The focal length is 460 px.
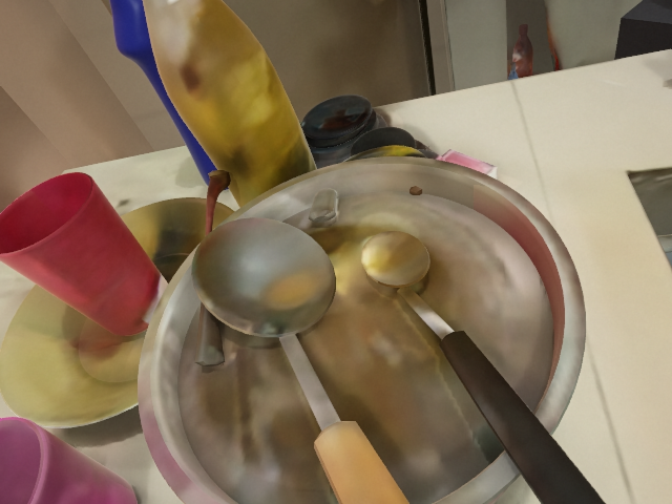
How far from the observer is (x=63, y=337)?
16.10 inches

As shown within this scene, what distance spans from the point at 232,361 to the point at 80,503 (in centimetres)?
10.6

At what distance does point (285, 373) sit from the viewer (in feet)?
0.792

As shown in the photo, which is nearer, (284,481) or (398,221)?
(284,481)

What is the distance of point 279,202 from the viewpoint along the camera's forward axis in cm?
31.4

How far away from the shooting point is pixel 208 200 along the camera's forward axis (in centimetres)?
31.0

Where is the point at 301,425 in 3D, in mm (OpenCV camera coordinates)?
(-16, 84, 219)

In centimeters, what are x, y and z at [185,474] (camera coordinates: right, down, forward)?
(-6.5, 9.5, 19.6)

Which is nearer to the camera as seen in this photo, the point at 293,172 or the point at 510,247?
the point at 510,247

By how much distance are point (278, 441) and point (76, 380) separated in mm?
242

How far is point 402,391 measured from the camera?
216 mm

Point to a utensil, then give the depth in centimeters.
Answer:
(212, 342), 25.6 centimeters

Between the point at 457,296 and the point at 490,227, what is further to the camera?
the point at 490,227

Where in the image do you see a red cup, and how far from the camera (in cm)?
(100,279), 33.6 cm

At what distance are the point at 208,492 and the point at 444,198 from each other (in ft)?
0.682

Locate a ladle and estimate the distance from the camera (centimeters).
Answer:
(235, 274), 28.1 centimeters

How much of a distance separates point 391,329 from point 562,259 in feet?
0.293

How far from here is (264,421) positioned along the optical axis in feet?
0.743

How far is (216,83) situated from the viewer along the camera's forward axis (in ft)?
0.955

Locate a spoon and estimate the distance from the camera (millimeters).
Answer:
[390, 248], 275 millimeters

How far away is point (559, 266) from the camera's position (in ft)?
0.690
